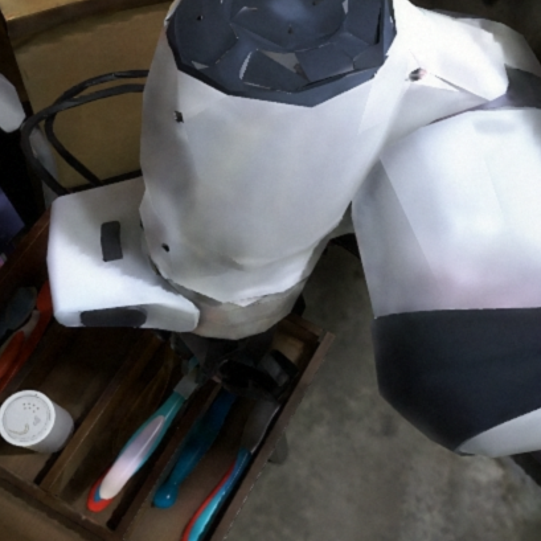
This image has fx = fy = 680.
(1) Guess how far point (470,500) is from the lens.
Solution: It's about 1280 mm away.
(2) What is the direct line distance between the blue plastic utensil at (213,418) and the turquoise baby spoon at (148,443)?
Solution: I'd say 113 mm.
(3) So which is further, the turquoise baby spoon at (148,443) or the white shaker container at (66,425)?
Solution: The white shaker container is deeper.
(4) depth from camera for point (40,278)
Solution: 658 mm from the camera.
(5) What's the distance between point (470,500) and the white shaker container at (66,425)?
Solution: That's roughly 942 mm.
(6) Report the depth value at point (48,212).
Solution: Close to 639 mm.
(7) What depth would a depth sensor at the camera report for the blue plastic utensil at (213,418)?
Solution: Its depth is about 606 mm.
